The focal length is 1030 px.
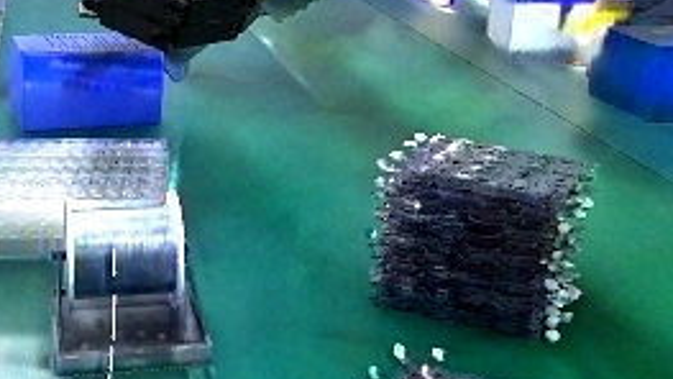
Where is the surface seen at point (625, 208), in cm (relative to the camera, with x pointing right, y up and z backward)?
(25.3, -1.6, -90.9)

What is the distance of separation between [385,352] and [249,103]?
22.62 inches

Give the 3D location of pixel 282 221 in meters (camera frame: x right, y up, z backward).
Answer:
(-0.043, -0.025, -0.825)

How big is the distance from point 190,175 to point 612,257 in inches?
14.46

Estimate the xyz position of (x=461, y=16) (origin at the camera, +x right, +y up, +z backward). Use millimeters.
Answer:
(219, 303, -1790)

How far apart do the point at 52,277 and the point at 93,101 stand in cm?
35.1

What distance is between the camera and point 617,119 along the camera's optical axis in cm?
119.2

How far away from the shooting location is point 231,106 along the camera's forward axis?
3.750 feet

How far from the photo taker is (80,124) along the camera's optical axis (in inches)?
40.08

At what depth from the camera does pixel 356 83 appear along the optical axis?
1.29 m

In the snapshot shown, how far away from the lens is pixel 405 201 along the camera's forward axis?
25.93 inches

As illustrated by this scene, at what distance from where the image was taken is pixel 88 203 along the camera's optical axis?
31.56 inches

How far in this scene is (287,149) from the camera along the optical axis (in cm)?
100.5

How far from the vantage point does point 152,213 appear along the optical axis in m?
0.60

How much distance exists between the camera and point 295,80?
1.27m

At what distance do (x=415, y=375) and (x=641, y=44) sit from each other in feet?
2.33
